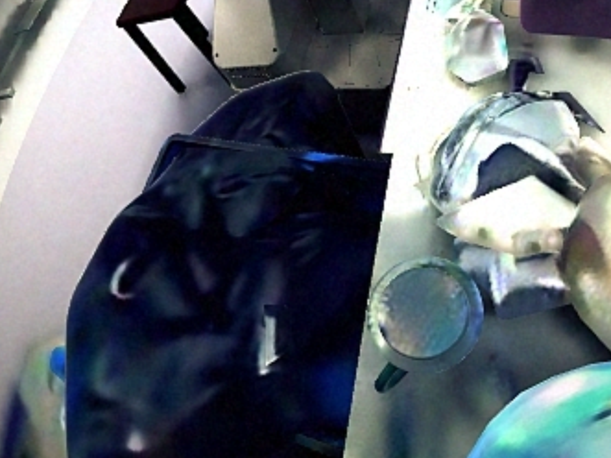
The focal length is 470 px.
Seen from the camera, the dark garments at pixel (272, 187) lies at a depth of 732 millimeters.
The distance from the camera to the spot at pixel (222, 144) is 821 millimeters.
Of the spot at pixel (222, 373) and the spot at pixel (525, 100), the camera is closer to the spot at pixel (525, 100).
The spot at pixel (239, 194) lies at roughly 739 millimeters from the camera.
